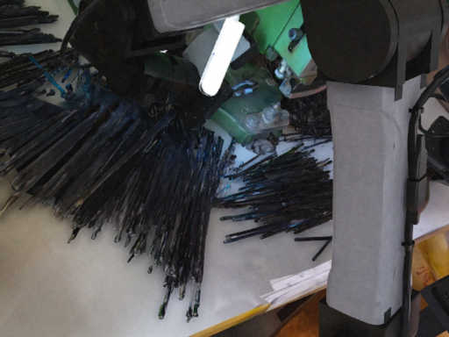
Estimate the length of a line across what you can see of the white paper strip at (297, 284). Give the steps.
Actual size ≈ 2.6 cm
Opposite edges: (293, 274), (302, 295)
Size in pixels = √((302 - 293)² + (295 - 274)²) = 23 px
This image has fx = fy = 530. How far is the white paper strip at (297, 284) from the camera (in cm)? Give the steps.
Depth = focal length · actual size / size in pixels = 530 · 2.6 / 23 = 59.9 cm
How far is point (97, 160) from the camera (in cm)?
59.8
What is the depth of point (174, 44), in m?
0.568
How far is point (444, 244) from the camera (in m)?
1.054
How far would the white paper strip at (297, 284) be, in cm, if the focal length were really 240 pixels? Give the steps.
Depth = focal length · actual size / size in pixels = 240 · 2.6 / 23 = 27.1 cm
